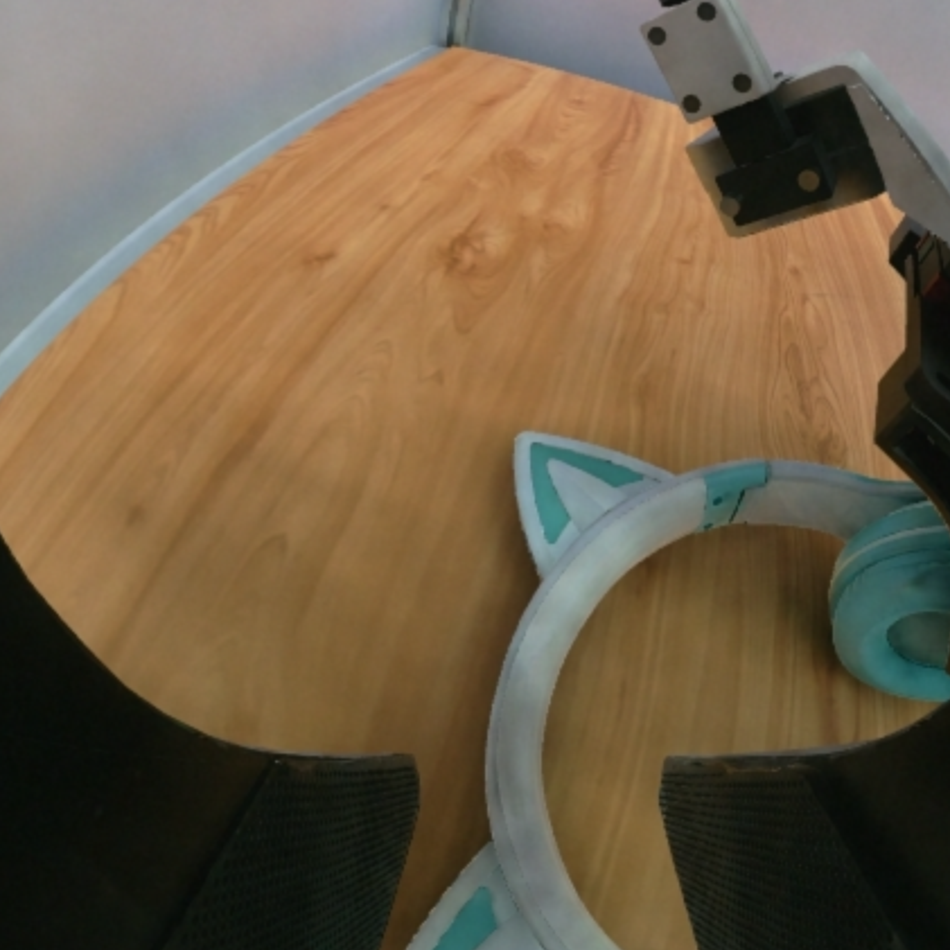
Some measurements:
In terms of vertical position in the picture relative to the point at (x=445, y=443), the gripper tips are further down.
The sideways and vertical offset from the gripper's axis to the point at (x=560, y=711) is 0.7 cm right and 3.6 cm down.
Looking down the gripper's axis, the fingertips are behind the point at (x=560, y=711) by 5.5 cm.
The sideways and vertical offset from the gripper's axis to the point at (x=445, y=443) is 3.3 cm left and 2.8 cm up.
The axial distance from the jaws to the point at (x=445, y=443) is 12.1 cm.
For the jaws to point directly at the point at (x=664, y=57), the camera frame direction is up.
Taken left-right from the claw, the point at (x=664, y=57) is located 2.3 cm right.
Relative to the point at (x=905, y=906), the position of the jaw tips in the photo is higher.
